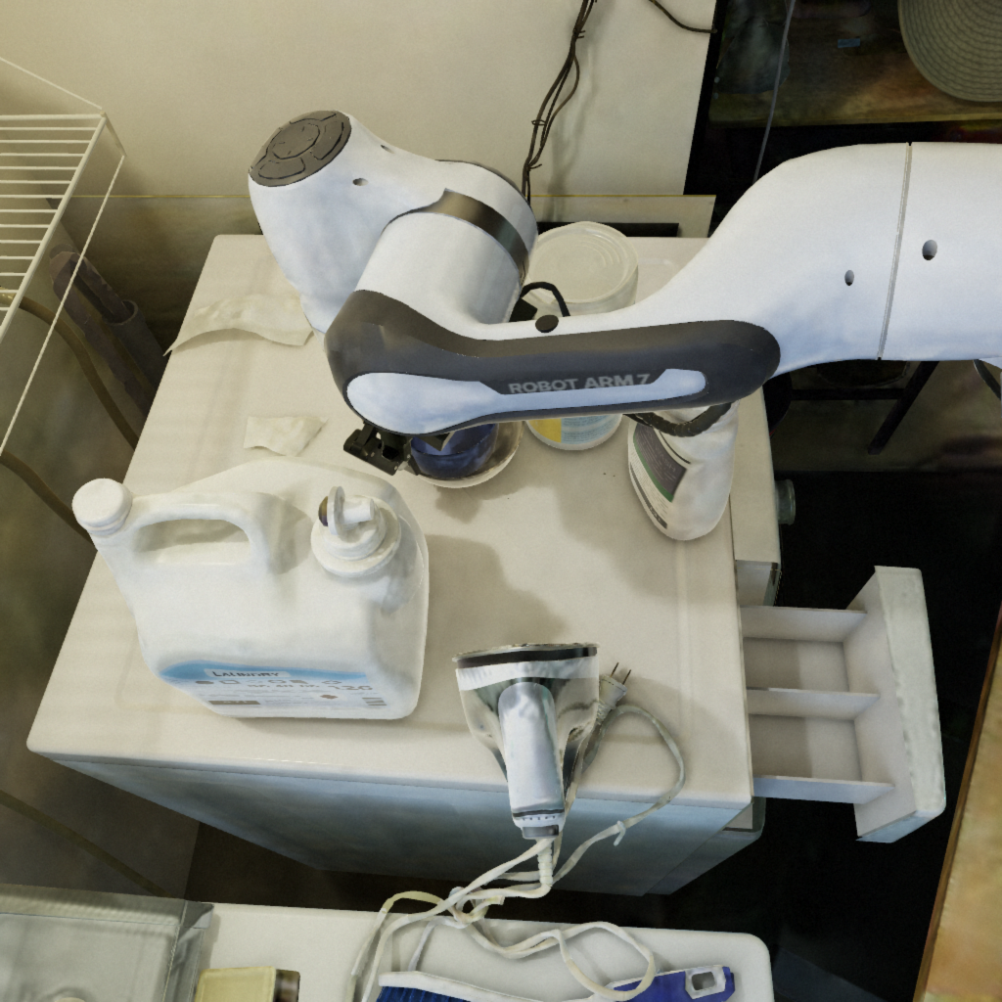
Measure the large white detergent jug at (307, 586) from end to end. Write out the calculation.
True span ≈ 24.1 cm
Edges: (117, 584), (428, 588)
Apparent span = √((428 - 117)² + (588 - 584)²) = 311 px
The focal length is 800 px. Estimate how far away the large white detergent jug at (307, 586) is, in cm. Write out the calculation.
Depth = focal length · true span / apparent span = 800 · 24.1 / 311 = 62.0 cm
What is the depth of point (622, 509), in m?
0.813
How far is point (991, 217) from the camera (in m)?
0.362
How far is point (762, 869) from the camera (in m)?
1.559
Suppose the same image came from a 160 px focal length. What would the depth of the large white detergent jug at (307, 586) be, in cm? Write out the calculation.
Depth = focal length · true span / apparent span = 160 · 24.1 / 311 = 12.4 cm
